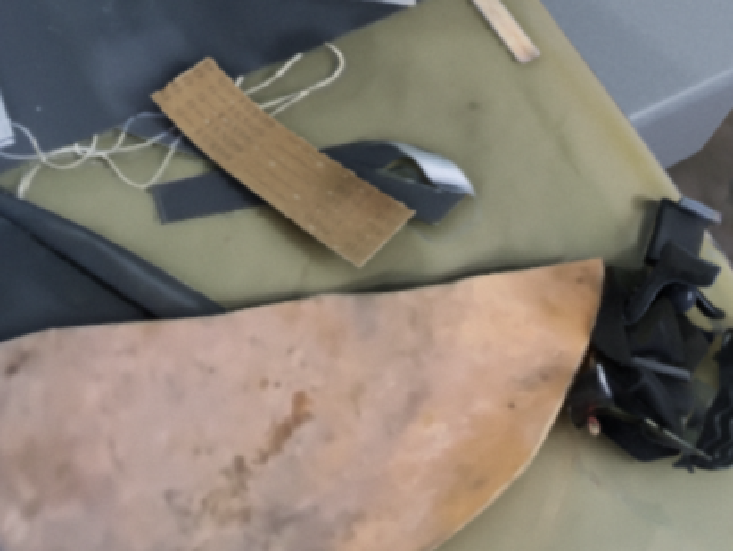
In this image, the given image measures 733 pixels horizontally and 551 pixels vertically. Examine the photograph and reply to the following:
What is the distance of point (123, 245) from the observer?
97.6cm

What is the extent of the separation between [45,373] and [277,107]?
27.2 centimetres

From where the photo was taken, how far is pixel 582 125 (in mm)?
1067

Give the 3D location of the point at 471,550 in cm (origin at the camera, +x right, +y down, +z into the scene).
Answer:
(6.7, 17.4, 90.4)

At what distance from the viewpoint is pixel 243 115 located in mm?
1032

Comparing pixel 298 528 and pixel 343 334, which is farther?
pixel 343 334

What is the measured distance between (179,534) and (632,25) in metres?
0.858

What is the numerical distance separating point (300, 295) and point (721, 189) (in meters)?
0.907

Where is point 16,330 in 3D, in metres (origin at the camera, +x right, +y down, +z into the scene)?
(-0.225, 0.035, 0.936)

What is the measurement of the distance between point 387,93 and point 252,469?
1.039 feet

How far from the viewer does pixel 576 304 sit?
0.981m

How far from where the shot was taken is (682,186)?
172.4 centimetres

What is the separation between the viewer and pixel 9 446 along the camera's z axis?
0.881 metres

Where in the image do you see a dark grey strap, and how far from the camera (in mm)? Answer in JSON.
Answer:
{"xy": [423, 200], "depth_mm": 1011}

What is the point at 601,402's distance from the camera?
0.922 m

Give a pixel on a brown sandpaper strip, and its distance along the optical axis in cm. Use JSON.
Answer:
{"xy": [329, 211], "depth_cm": 99.2}

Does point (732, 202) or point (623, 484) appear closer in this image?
point (623, 484)

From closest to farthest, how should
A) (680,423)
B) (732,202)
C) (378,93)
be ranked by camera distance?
1. (680,423)
2. (378,93)
3. (732,202)

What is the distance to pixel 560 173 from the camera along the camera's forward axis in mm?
1046
